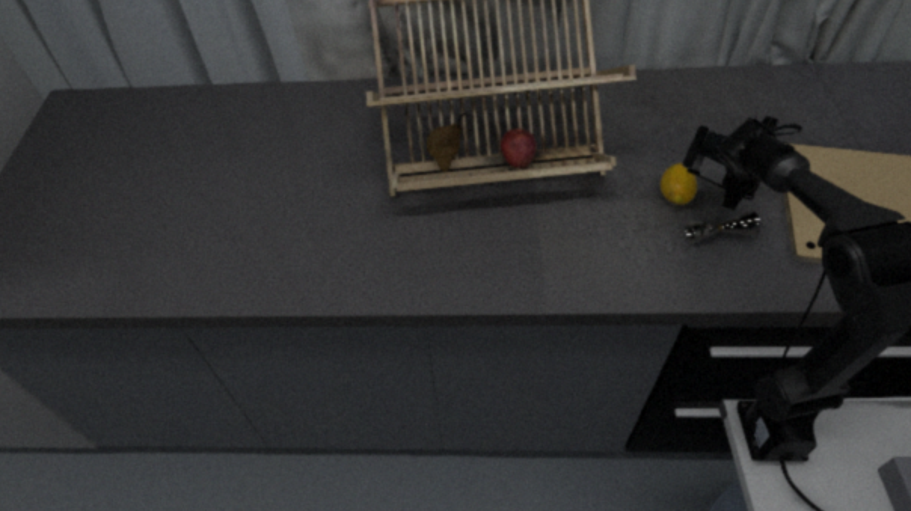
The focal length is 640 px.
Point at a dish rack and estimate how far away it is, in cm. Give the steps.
Position in the image: (608, 77)
Edges: (366, 95), (634, 68)
Apparent size = sqrt((634 - 366)**2 + (95 - 68)**2) = 269 px
True size ~ 44.8 cm
Depth = focal length * true size / apparent size = 640 * 44.8 / 269 = 106.6 cm
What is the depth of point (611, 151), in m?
1.301
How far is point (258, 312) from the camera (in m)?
1.121
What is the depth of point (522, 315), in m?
1.083
